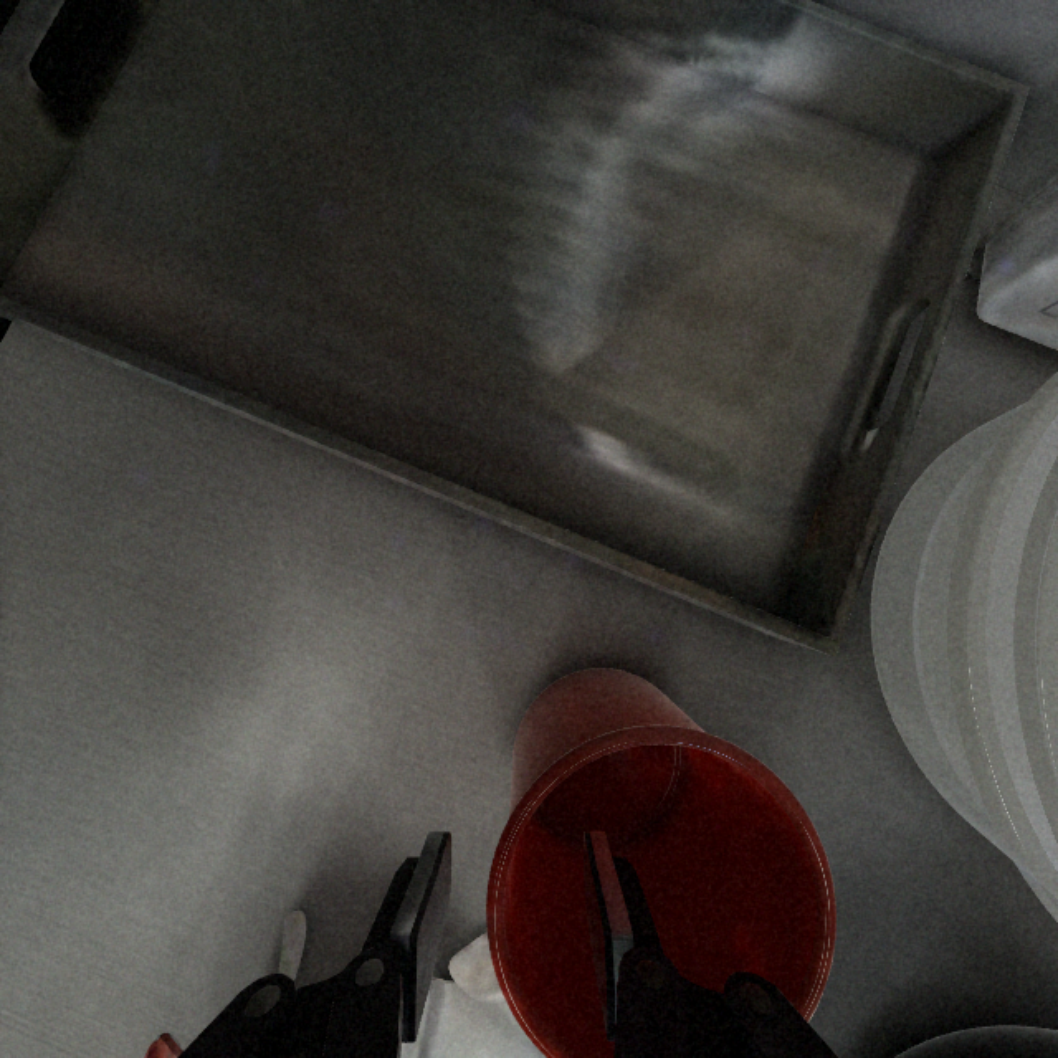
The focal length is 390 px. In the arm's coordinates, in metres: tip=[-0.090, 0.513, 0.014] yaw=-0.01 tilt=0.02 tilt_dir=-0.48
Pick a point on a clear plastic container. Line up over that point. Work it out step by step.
Clear plastic container: pixel (946, 698)
Spot straight below the gripper: (517, 768)
Error right in the image: about 0.156 m
Error up in the image: about 0.045 m
Image right, in the arm's axes = (cos(yaw), sin(yaw)) = (cos(-0.01), sin(-0.01)) = (1.000, -0.010)
Image up, in the arm's axes = (-sin(yaw), cos(yaw)) = (0.010, 1.000)
Move = error right * image right + error up * image up = 0.156 * (1.000, -0.010) + 0.045 * (0.010, 1.000) = (0.156, 0.043) m
Target = tip + move = (-0.090, 0.513) + (0.156, 0.043) = (0.066, 0.556) m
Length of the move = sqrt(0.156^2 + 0.043^2) = 0.162 m
Lined up to begin with (within 0.02 m)? 0.162 >= 0.02, so no
